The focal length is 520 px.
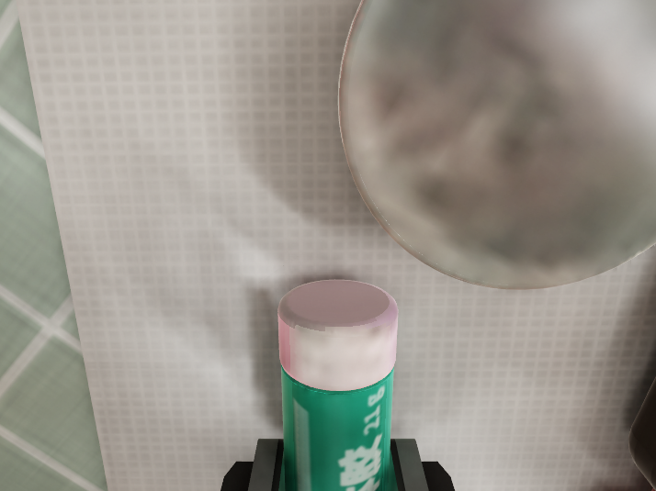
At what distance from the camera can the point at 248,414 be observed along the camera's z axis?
144 millimetres

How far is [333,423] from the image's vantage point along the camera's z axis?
4.27 inches

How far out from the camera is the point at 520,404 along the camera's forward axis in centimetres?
14.3

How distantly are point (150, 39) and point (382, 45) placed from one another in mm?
65

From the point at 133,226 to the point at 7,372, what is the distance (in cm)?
5.9

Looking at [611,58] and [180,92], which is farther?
[180,92]

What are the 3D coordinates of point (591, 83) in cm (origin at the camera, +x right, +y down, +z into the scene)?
(3.6, -2.2, 7.1)

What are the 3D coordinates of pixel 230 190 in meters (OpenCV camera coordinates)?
(-0.023, -0.013, 0.123)

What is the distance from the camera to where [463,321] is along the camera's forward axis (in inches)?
5.30

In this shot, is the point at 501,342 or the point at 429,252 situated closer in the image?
the point at 429,252

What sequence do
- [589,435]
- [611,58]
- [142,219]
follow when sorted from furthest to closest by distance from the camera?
[589,435]
[142,219]
[611,58]

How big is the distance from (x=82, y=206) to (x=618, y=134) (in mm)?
112

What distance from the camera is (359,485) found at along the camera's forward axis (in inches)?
4.53

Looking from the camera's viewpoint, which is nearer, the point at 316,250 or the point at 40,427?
the point at 316,250

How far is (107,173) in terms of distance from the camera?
4.79 inches

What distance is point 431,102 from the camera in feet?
0.234

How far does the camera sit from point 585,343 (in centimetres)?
13.7

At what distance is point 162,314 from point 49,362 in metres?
0.037

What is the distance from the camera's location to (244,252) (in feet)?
0.420

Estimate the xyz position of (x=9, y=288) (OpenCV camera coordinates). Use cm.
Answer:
(-8.2, 1.1, 13.4)

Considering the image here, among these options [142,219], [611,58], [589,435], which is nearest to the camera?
[611,58]

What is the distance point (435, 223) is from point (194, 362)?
87 mm

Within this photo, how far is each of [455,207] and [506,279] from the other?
0.014 meters
